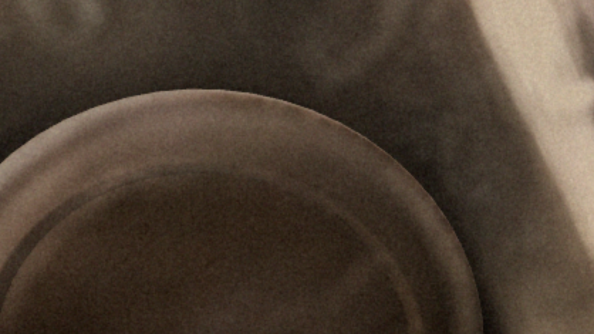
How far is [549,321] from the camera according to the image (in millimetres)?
116

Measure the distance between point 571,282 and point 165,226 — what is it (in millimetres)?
70

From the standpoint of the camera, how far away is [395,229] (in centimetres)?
10.1

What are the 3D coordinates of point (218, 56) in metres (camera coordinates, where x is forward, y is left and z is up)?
(0.099, 0.012, 0.017)

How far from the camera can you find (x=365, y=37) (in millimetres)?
100

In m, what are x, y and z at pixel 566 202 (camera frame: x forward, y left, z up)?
(0.109, -0.045, -0.006)

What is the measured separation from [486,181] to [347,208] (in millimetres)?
25

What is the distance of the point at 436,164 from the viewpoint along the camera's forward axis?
0.349 ft

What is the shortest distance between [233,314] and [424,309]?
3.1cm

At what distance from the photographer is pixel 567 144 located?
0.11m

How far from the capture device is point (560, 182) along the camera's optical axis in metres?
0.11

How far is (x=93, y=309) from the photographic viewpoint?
0.10 metres

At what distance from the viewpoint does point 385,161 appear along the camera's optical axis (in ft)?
0.32

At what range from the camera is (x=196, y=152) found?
94 millimetres

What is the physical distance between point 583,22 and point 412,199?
3.7 centimetres

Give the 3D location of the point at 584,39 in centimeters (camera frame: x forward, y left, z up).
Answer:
(10.1, -4.4, 1.9)

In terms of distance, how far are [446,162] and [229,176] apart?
36mm

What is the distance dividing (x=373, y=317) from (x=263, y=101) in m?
0.04
